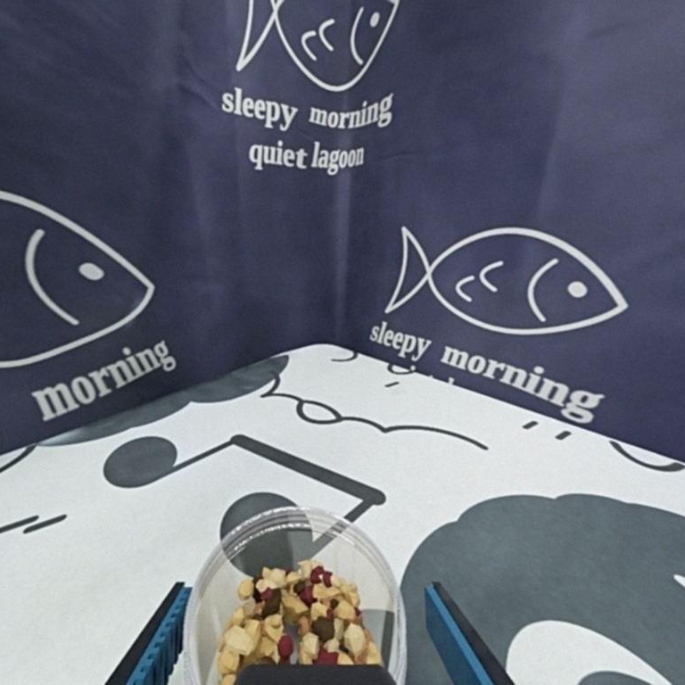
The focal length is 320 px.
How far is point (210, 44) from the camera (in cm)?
34.4
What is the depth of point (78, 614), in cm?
16.7
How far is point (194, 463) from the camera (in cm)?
27.3
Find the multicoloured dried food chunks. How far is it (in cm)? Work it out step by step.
Position in the image: (324, 624)
Endpoints: (299, 632), (343, 632)
Size in the image = 343 - 299 = 44 px
True size ≈ 1.8 cm
Distance = focal length * true size / size in the image = 320 * 1.8 / 44 = 13.1 cm
